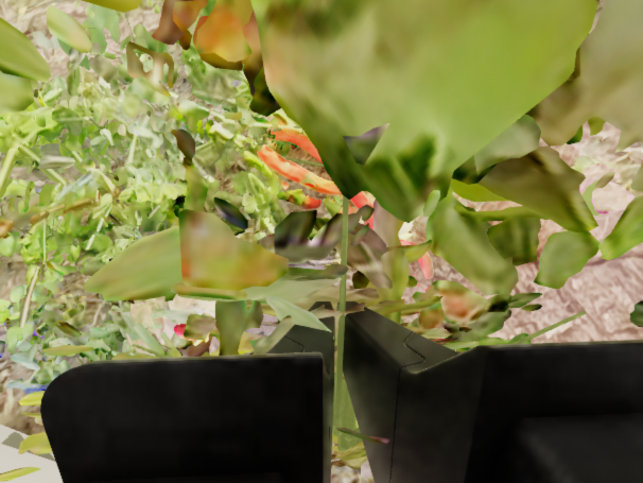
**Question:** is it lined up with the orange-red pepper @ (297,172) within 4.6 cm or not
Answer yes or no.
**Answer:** Yes

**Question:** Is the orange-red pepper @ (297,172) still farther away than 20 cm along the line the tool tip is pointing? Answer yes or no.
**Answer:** Yes

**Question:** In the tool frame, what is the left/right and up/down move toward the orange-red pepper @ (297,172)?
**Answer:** Left 0.7 cm; up 1.9 cm

